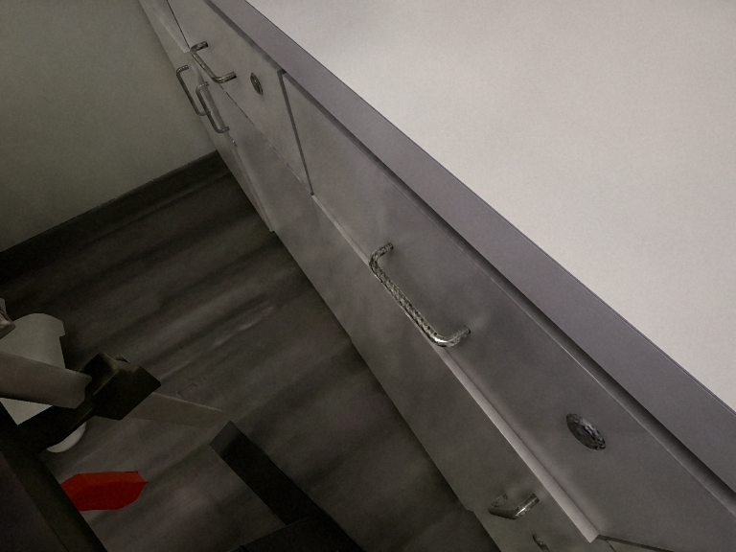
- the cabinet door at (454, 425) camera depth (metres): 0.457
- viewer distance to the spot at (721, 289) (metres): 0.154
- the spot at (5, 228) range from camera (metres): 1.134
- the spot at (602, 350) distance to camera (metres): 0.171
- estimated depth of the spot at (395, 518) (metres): 0.834
